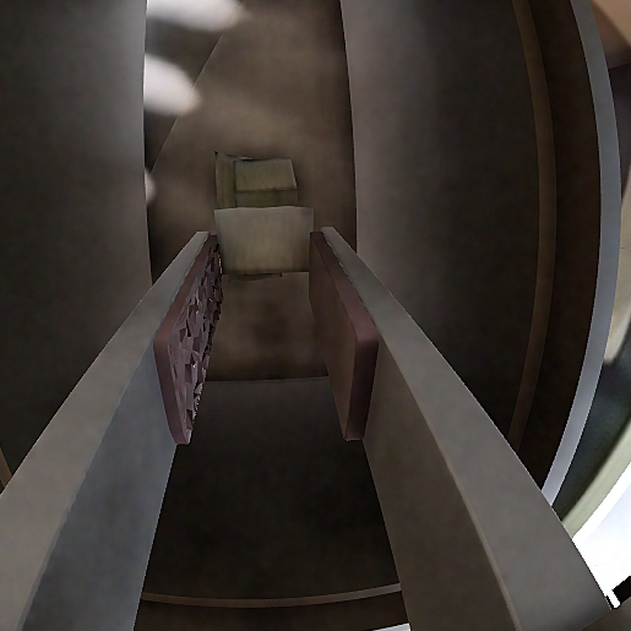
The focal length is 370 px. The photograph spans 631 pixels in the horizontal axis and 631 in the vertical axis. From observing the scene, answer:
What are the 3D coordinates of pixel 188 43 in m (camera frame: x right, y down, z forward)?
(-0.055, -0.125, 0.130)

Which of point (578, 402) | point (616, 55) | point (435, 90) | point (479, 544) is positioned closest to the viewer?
point (479, 544)

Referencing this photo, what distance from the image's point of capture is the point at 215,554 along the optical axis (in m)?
0.075

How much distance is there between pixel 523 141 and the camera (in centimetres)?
4.8

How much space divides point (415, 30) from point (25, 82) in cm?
9.3

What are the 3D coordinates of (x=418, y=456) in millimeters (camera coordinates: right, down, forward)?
(10, 14, 34)

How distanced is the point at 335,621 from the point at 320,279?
76mm

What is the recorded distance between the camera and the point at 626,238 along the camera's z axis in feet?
0.440

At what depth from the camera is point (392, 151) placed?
10.4 cm

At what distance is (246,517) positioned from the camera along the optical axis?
8.9 centimetres

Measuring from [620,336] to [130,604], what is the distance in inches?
7.25

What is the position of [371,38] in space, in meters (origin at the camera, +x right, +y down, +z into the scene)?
(0.023, -0.093, 0.101)

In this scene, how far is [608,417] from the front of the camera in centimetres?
11.9

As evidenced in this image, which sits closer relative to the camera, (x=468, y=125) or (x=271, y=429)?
(x=468, y=125)

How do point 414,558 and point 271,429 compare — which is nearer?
point 414,558

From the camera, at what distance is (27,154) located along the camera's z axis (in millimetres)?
53

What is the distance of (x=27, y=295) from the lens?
58 millimetres

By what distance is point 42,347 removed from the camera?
0.064m

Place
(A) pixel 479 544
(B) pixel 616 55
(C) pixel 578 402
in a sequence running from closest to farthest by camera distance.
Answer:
(A) pixel 479 544
(C) pixel 578 402
(B) pixel 616 55

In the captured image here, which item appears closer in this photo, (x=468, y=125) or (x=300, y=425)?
(x=468, y=125)

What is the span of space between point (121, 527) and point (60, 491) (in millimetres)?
11

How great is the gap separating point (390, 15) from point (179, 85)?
0.102m

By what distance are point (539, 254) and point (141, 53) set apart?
6.34 inches
